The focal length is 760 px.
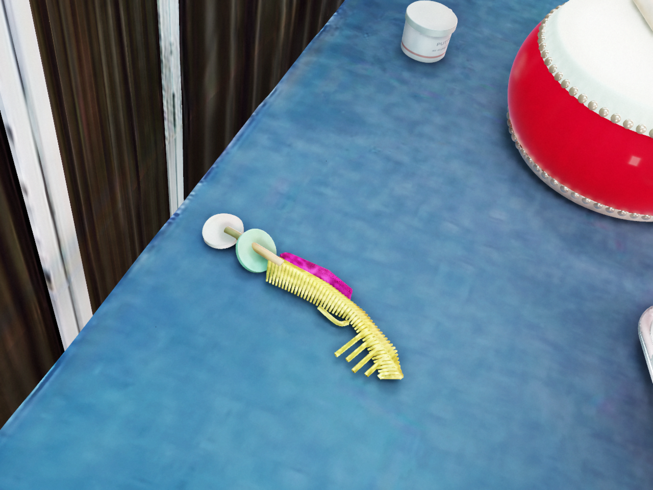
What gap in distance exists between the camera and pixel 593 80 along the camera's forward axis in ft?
2.114

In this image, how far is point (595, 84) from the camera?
2.109ft

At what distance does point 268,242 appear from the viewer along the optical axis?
62.7cm

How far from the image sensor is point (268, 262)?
2.015 feet

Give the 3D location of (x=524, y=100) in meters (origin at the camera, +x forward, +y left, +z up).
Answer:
(0.701, -0.184, 0.134)

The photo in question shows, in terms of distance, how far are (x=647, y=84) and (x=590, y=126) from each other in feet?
0.195

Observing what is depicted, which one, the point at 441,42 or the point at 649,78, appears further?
the point at 441,42

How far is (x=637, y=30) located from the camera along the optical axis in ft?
2.305

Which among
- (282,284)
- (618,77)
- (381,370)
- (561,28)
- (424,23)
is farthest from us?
(424,23)

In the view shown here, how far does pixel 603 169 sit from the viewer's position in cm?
65.7

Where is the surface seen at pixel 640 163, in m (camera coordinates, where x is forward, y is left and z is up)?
(0.641, -0.267, 0.070)

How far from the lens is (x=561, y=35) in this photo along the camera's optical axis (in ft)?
2.241

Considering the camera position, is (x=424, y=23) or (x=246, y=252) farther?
(x=424, y=23)

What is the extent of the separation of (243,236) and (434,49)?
354mm

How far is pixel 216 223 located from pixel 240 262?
0.051m

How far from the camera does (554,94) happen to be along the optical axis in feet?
2.196

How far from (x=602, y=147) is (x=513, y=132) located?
11.6 centimetres
